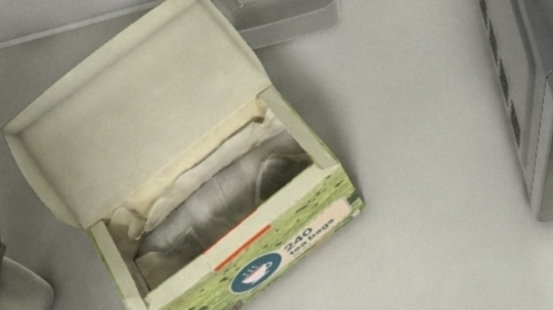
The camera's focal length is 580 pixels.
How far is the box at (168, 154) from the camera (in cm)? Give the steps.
Physical size: about 31.3 cm
Edges: (90, 54), (269, 285)
Apparent size = sqrt((269 - 90)^2 + (285 - 54)^2) = 292 px
Distance = focal length * physical size / apparent size = 580 * 31.3 / 292 = 62.2 cm
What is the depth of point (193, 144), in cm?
61.5
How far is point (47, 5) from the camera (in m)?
0.877
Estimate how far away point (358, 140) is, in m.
0.706
